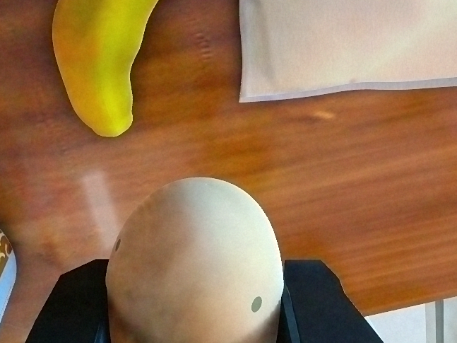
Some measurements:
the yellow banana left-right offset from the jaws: 31 mm left.
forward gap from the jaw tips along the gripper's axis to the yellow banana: 68 mm.
